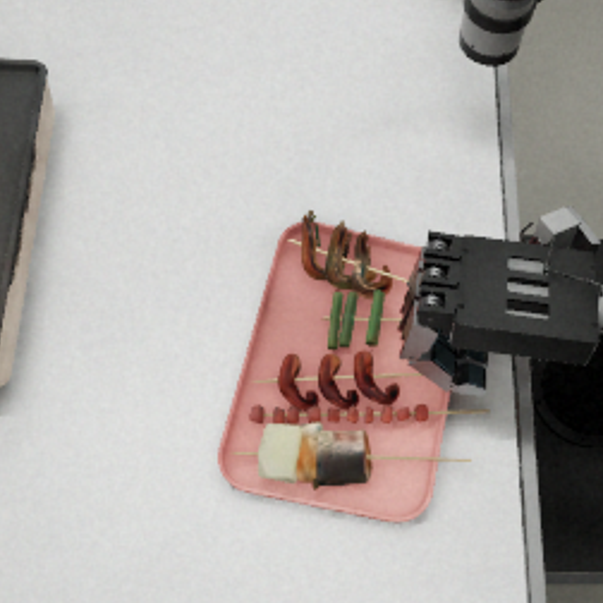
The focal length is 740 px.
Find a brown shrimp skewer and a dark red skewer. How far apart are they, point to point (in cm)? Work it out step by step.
Brown shrimp skewer: pixel (360, 276), depth: about 78.8 cm
Dark red skewer: pixel (326, 379), depth: about 74.4 cm
Gap across the image: about 11.4 cm
Depth gap = 78.8 - 74.4 = 4.4 cm
Straight-line distance = sqrt(gap across the image^2 + depth gap^2) = sqrt(11.4^2 + 4.4^2) = 12.2 cm
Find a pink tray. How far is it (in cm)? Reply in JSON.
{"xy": [403, 496], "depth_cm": 72.8}
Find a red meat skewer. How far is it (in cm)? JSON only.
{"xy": [312, 412], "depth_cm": 73.5}
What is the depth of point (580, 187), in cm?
180.4
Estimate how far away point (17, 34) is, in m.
0.876
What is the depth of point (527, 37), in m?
1.960
